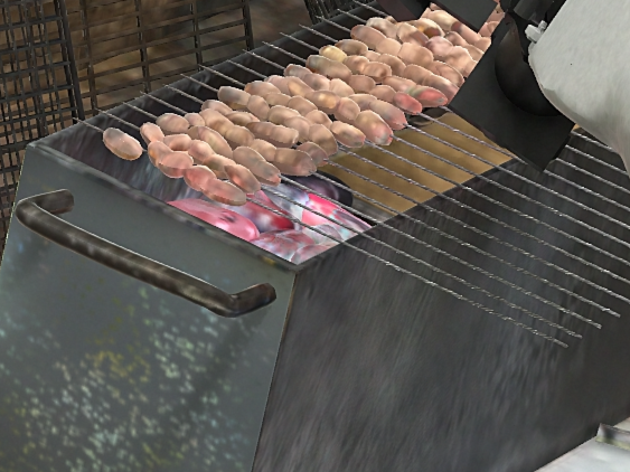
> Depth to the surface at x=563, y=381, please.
It's roughly 327 cm from the lens.
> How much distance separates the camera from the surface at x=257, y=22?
Close to 387 cm.
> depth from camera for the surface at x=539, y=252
316 cm.
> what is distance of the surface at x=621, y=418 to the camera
About 338 cm.
